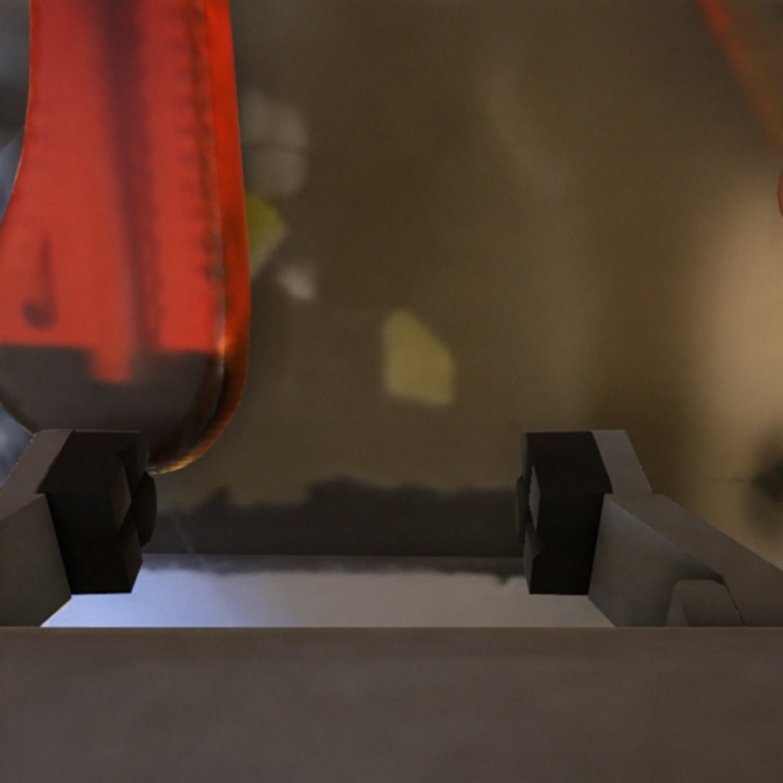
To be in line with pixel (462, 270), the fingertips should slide 2 cm right.
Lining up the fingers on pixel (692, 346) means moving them 6 cm right and 1 cm up.
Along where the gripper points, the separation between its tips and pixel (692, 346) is 2 cm.
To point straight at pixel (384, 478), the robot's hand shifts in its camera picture down.
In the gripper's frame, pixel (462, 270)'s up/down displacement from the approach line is 2 cm up.
